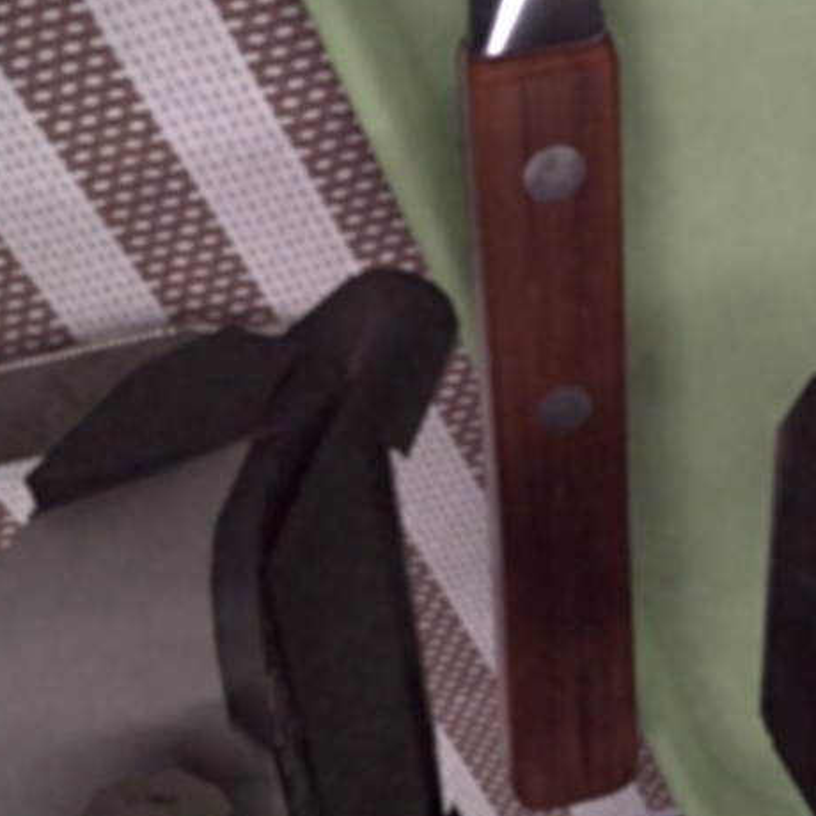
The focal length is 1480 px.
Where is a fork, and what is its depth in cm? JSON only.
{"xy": [518, 27], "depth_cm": 12.1}
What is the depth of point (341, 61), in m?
0.125
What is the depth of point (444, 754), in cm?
21.9
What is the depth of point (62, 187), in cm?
15.2
